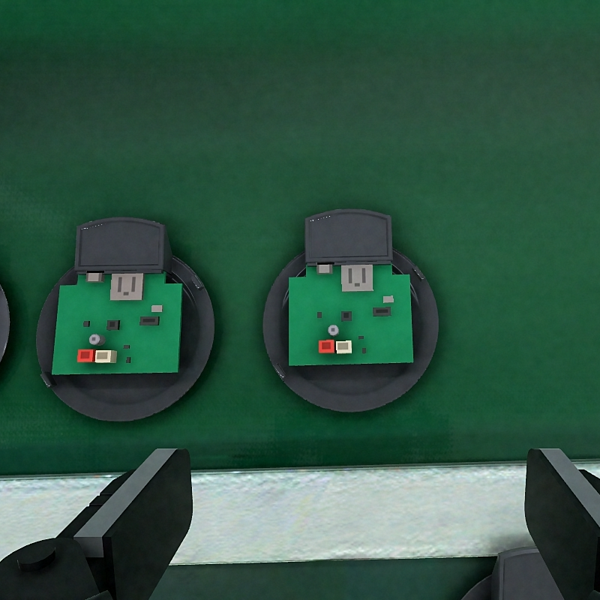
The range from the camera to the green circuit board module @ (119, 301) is 0.239m.
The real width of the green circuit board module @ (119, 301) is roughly 0.089m.
